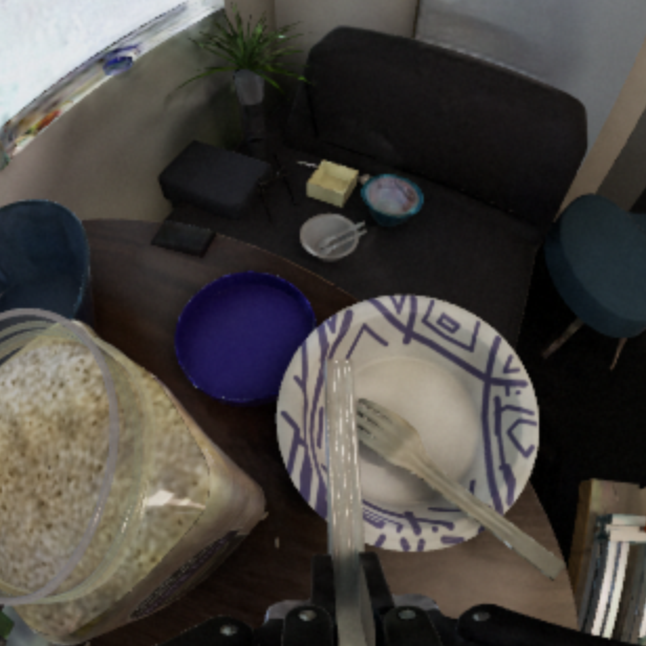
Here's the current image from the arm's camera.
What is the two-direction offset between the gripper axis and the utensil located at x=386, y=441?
2.8cm to the right, then 3.4cm up.
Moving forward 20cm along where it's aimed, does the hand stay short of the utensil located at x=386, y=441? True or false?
False.
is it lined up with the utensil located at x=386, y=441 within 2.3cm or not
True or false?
False.
